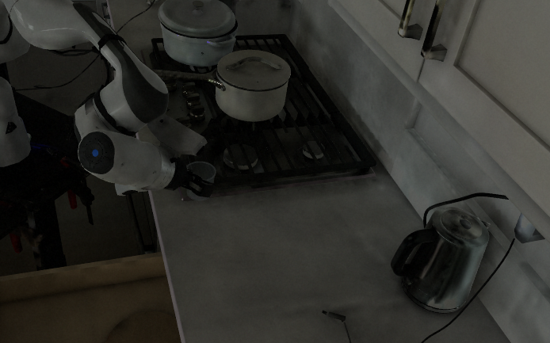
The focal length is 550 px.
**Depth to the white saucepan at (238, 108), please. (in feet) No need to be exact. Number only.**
5

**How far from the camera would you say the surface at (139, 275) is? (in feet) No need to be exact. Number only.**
4

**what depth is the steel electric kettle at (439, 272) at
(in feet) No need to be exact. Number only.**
4

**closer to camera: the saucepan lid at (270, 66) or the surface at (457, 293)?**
surface at (457, 293)

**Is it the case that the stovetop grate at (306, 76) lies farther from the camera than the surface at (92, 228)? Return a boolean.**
False

